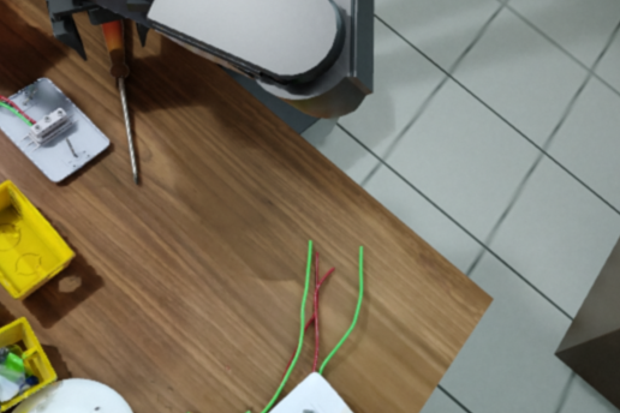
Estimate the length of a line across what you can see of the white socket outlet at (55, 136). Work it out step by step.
Physical size ≈ 12.1 cm
Opposite edges: (14, 94), (83, 164)
Size in the image = √((83 − 14)² + (164 − 94)²) = 98 px
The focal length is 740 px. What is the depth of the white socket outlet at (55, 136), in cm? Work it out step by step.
Distance = focal length × physical size ÷ size in the image = 740 × 12.1 ÷ 98 = 91.4 cm
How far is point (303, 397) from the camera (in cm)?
77.5
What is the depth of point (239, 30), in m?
0.591
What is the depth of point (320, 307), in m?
0.876
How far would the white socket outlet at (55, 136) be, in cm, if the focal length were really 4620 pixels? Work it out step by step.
Distance = focal length × physical size ÷ size in the image = 4620 × 12.1 ÷ 98 = 570.4 cm
